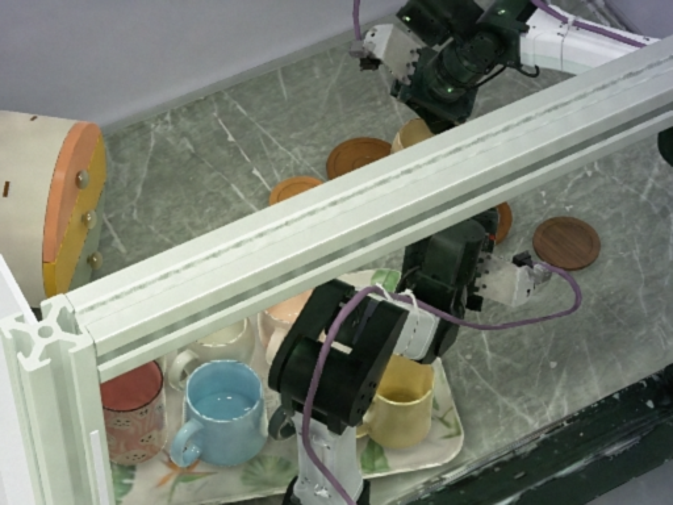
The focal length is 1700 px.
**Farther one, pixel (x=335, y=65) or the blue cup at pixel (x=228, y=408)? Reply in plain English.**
Farther: pixel (x=335, y=65)

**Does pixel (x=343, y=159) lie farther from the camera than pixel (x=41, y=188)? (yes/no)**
Yes

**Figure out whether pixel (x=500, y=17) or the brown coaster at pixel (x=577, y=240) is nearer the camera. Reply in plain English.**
Pretty sure it's pixel (x=500, y=17).

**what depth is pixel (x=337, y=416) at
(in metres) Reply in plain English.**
1.62 meters.

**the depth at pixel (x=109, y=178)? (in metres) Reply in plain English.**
It's roughly 2.33 meters from the lens.

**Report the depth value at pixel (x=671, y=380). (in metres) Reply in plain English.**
Maybe 2.10 meters.

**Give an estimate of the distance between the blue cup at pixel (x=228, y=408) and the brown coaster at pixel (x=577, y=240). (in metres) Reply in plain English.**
The distance is about 0.54 meters.

